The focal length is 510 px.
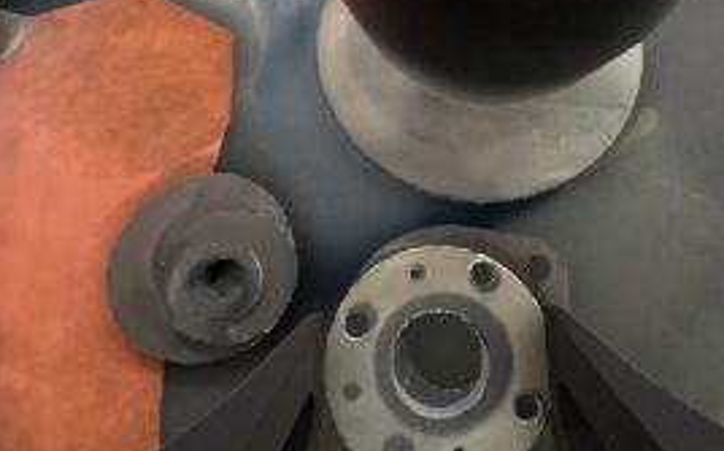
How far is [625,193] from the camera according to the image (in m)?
0.151

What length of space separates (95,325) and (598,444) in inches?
5.44

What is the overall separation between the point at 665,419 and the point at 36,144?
0.187 metres

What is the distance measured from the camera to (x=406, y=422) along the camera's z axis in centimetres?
10.7

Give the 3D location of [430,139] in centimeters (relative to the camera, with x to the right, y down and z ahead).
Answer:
(2.3, -2.7, 14.8)

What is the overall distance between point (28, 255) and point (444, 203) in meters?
0.126

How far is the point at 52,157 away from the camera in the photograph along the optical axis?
17.5cm

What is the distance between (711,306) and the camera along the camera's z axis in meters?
0.144

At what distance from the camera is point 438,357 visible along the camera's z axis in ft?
0.500

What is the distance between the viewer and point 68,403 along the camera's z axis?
16.3cm

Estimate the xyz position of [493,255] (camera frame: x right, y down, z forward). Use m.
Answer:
(0.033, 0.005, 0.119)

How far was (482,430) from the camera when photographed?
104 mm

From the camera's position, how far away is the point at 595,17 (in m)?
0.076

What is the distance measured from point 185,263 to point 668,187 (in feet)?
0.482
